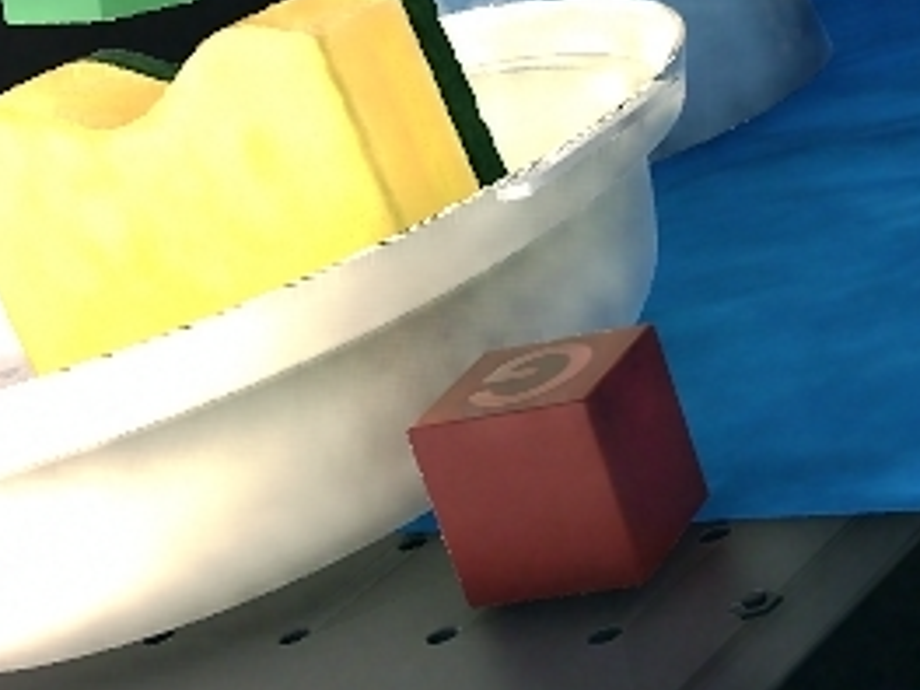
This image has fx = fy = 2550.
**Distance from the red cube located at 624,481 to the blue cloth located at 897,327 (millimeters)?**
91 mm.

**Quick check: width of the red cube located at 624,481 (millimeters)?**
40 mm.

**At what distance from the camera does the blue cloth appear (millimeters)?**
438 mm.

